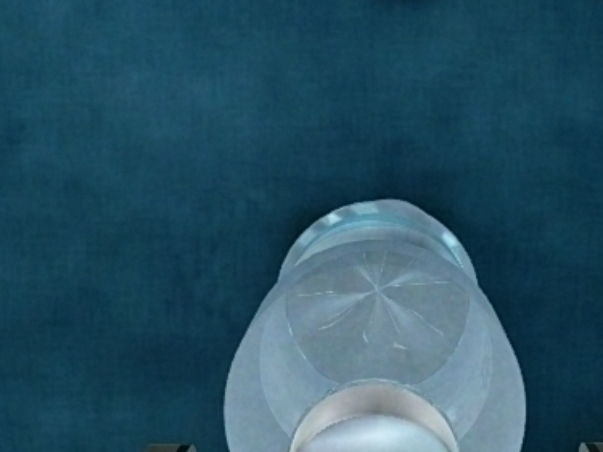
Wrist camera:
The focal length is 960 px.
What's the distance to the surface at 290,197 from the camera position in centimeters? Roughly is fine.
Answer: 31 centimetres
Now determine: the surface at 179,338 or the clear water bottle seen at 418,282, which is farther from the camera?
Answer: the surface at 179,338
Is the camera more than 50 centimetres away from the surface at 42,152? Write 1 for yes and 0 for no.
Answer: 0
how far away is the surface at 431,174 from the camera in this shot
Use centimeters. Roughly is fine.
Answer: 31 centimetres
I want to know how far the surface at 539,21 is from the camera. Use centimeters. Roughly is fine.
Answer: 30 centimetres
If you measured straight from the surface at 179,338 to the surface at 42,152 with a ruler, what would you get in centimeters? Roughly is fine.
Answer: 7 centimetres
